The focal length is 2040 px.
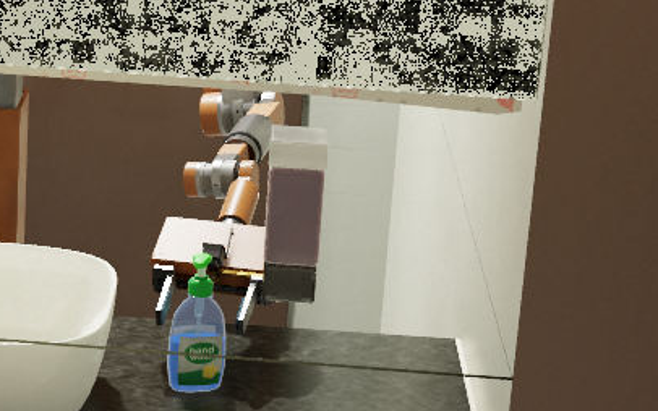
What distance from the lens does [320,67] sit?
6.631 ft

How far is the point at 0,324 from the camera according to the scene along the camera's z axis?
2472mm

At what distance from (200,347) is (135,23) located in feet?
1.692

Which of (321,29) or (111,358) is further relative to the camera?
(111,358)

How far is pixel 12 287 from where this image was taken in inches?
97.65

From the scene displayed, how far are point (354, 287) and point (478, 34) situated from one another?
2.296 meters

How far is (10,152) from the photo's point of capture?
10.081 ft

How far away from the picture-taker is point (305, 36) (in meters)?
2.006

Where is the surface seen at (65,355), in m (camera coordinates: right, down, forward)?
(-0.283, 0.161, 2.186)

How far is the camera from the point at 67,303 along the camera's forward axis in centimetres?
246.7

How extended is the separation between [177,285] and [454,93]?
602mm

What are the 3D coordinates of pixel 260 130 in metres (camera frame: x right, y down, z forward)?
(-0.094, -0.103, 2.792)

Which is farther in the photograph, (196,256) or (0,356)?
(196,256)

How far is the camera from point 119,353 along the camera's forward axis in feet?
8.238

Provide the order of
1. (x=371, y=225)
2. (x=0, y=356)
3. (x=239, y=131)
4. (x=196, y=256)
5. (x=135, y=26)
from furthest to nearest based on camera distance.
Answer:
(x=371, y=225), (x=239, y=131), (x=196, y=256), (x=0, y=356), (x=135, y=26)

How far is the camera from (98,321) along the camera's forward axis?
2411mm

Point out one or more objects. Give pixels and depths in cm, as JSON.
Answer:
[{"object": "wall soap dispenser", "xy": [287, 241], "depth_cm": 206.5}]

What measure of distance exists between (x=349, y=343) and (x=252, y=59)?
0.683 metres
